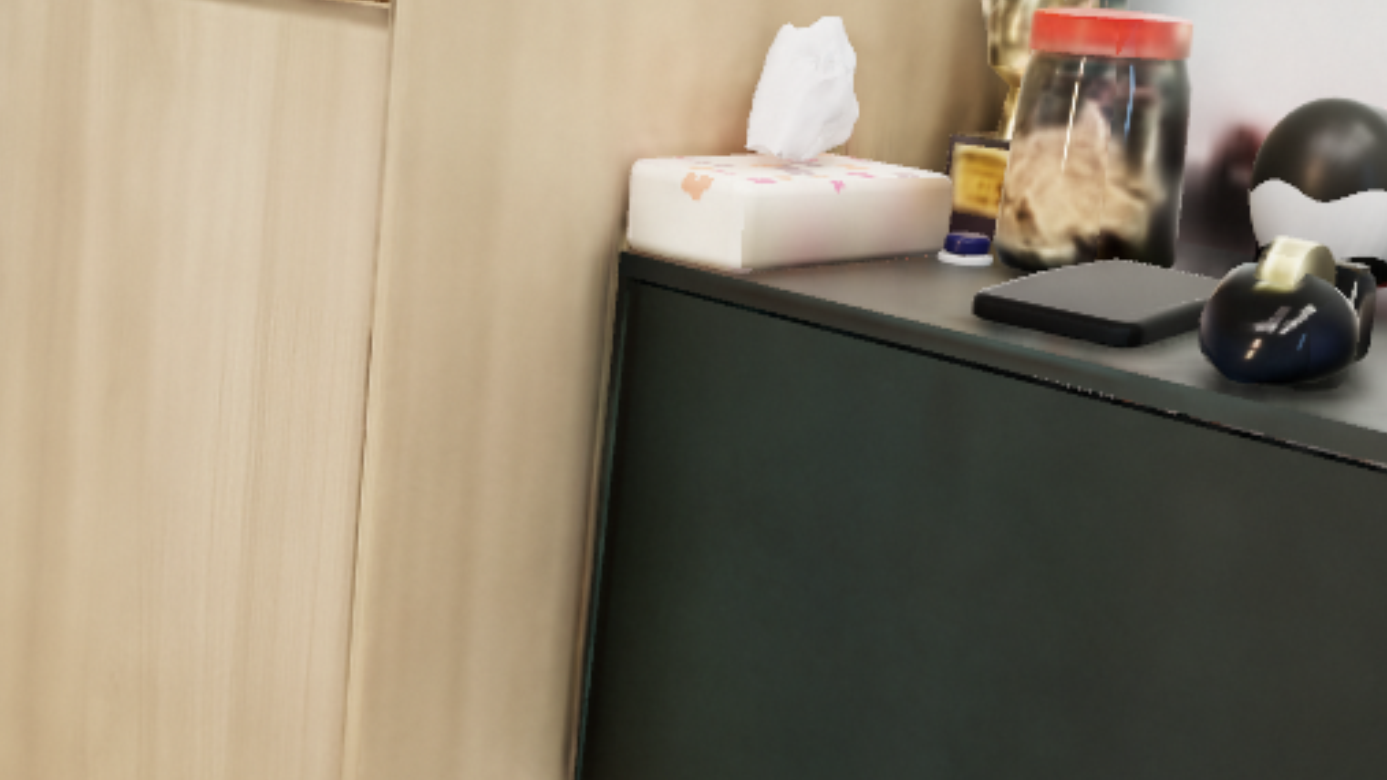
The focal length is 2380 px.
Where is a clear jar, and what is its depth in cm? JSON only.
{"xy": [1114, 132], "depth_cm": 144.0}
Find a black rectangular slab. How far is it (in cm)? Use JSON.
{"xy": [1180, 302], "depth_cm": 131.7}
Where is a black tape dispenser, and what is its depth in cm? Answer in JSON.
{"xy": [1257, 338], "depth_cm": 117.7}
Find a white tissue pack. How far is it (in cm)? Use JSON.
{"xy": [841, 195], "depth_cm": 143.1}
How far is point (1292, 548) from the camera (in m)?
1.138
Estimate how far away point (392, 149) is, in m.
1.324
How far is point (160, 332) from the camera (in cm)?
150.7
